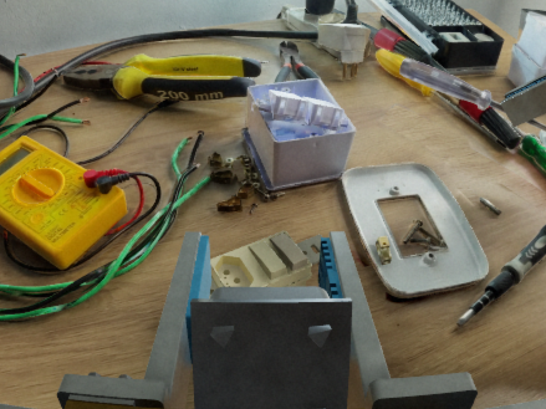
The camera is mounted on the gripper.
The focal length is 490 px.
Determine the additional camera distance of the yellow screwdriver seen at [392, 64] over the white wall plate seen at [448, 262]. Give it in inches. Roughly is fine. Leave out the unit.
7

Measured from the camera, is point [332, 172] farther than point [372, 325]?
yes

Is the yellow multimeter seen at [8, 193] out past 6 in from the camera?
yes

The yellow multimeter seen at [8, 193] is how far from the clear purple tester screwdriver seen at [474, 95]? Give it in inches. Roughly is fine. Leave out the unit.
15

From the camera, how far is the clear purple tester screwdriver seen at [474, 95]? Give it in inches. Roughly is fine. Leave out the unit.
15

